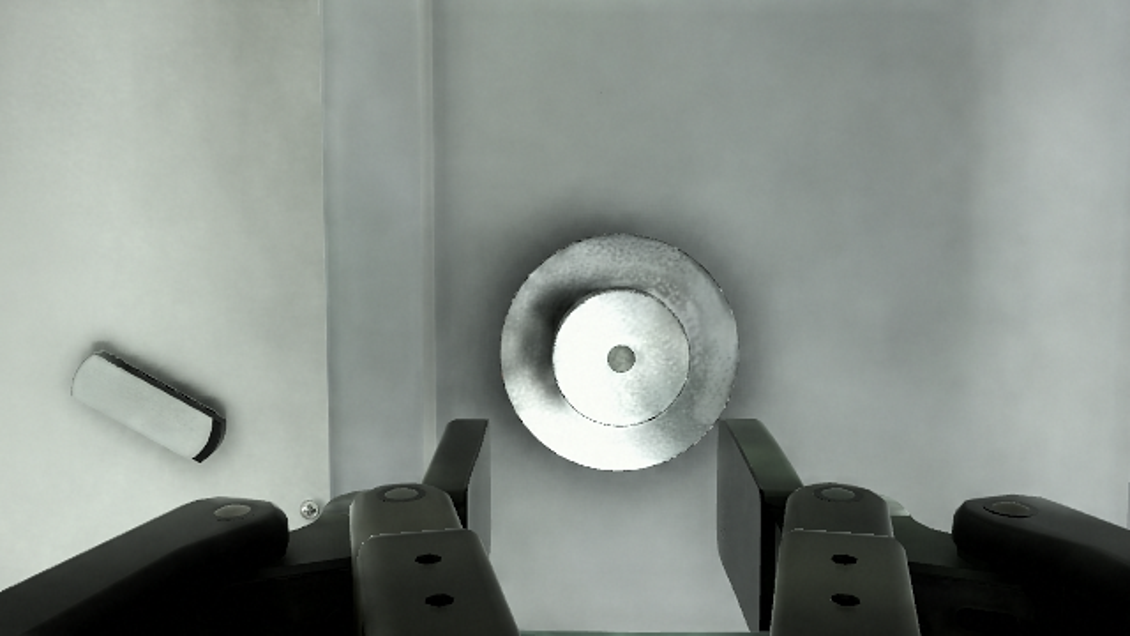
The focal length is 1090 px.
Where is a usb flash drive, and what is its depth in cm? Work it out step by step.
Position in the image: (163, 407)
Edges: (77, 367), (219, 445)
Apparent span = sqrt((219 - 77)^2 + (445 - 367)^2) = 162 px
True span: about 5.5 cm
Depth = focal length * true span / apparent span = 1090 * 5.5 / 162 = 37.0 cm
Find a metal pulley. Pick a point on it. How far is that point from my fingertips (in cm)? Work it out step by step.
Where the fingertips would meet: at (605, 480), depth: about 17.6 cm
Metal pulley: at (602, 352), depth: about 19.5 cm
Forward = object depth - fingertip depth = 19.5 - 17.6 = 1.9 cm
Right of the fingertips: about 0.0 cm
Down from the fingertips: about -2.0 cm
Distance = sqrt(forward^2 + right^2 + down^2) = sqrt(1.9^2 + 0.0^2 + (-2.0)^2) = 2.8 cm
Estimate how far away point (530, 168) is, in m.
0.21
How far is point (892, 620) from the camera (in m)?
0.09
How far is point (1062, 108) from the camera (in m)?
0.21
